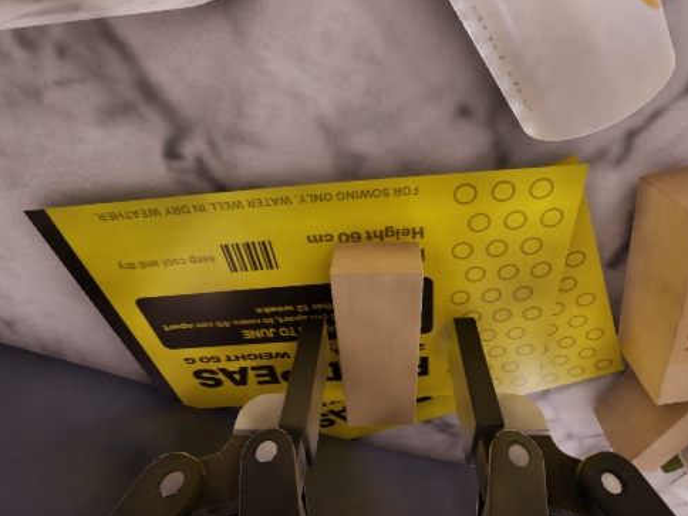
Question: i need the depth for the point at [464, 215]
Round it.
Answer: The depth is 10 centimetres.

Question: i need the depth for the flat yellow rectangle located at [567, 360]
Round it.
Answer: The depth is 14 centimetres.

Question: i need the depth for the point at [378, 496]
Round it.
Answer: The depth is 18 centimetres.

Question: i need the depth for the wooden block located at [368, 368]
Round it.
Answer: The depth is 12 centimetres.

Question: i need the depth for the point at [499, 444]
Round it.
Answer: The depth is 9 centimetres.

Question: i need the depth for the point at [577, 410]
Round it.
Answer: The depth is 17 centimetres.

